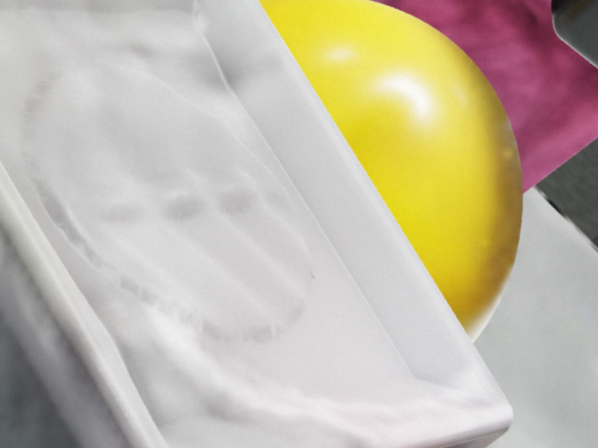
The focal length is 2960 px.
[INFO] further back: pixel (x=48, y=260) or pixel (x=452, y=222): pixel (x=452, y=222)
[INFO] pixel (x=400, y=148) distance from lens: 41.0 cm
[INFO] estimated depth of pixel (x=479, y=189): 41.5 cm
[INFO] nearer to lens (pixel (x=405, y=200) / pixel (x=182, y=110)): pixel (x=182, y=110)
[INFO] pixel (x=438, y=150) range from camera: 41.2 cm
